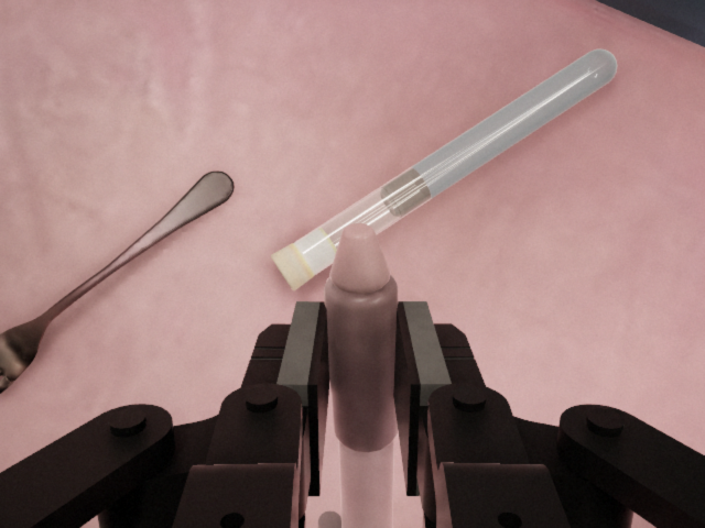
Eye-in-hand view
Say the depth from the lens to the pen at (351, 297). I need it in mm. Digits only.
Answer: 126
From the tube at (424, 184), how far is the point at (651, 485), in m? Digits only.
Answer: 0.249
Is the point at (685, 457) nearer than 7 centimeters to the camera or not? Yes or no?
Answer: No.
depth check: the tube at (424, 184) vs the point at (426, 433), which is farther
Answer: tube at (424, 184)
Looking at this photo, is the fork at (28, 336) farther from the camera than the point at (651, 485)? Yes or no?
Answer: Yes.
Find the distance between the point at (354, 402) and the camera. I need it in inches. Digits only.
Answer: 5.4
